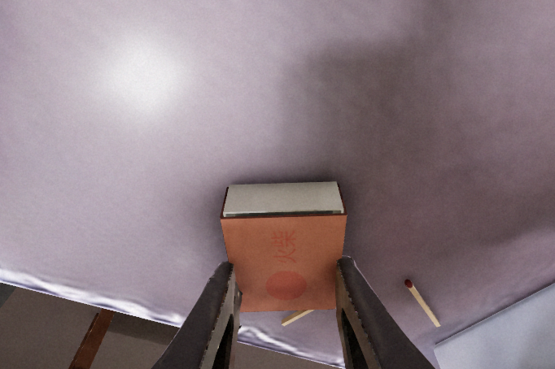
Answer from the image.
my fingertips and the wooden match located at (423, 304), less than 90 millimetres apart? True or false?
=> True
